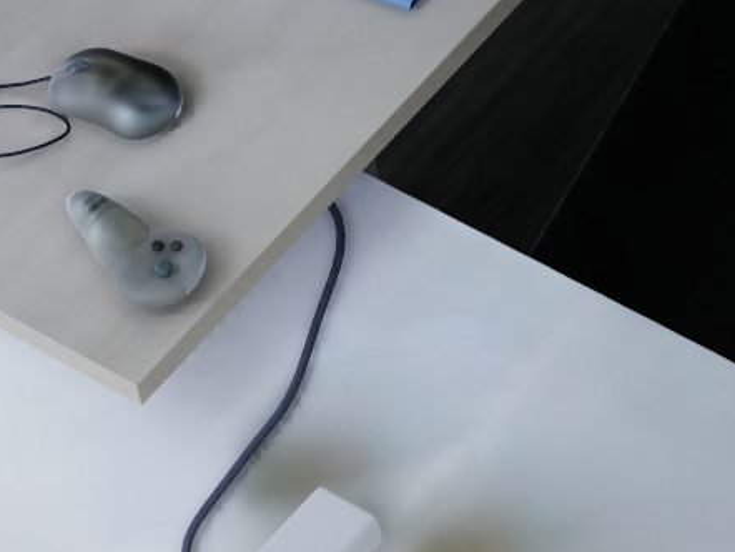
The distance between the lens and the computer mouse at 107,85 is 4.60 metres.
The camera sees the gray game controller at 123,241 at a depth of 4.49 metres.
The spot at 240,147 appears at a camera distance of 4.59 metres.
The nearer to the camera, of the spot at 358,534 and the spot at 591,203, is the spot at 358,534.
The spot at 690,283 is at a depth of 4.98 metres.
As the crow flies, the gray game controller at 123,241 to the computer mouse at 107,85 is 0.17 metres.
